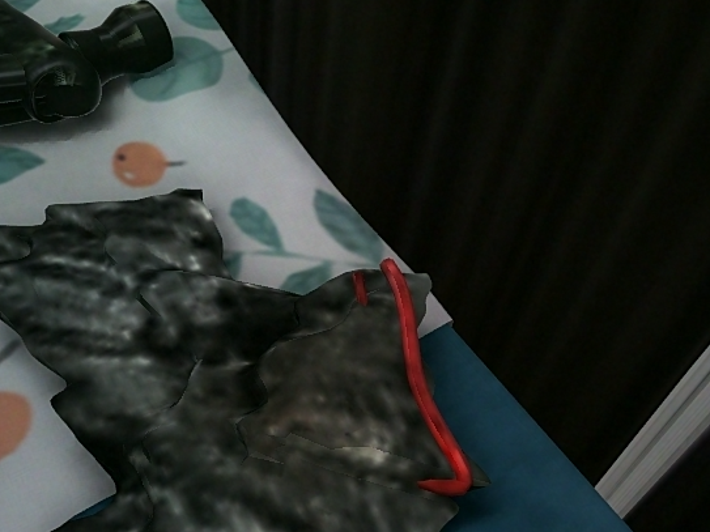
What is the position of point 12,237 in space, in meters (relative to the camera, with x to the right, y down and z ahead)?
(-0.100, -0.008, 0.239)

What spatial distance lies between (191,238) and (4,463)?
82 mm

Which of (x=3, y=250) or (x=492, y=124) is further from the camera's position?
(x=492, y=124)

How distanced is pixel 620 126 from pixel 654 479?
0.28 m

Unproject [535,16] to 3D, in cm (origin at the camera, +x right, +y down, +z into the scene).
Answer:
(9.6, -13.4, 45.0)

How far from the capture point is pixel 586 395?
0.63 m

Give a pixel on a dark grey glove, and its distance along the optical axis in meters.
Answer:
(97, 292), 0.227 meters

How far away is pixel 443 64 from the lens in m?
0.50

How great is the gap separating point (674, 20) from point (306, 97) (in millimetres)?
256

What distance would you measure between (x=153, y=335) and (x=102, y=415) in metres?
0.03

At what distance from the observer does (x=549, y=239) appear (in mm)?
551

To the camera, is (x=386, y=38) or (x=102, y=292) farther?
(x=386, y=38)

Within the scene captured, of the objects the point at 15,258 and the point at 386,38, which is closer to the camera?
the point at 15,258

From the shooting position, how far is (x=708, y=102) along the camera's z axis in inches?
16.97

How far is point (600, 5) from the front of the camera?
1.405ft

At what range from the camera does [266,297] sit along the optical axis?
0.23 m

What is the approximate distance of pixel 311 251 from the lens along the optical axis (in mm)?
261

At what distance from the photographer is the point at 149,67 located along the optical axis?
29.9 centimetres
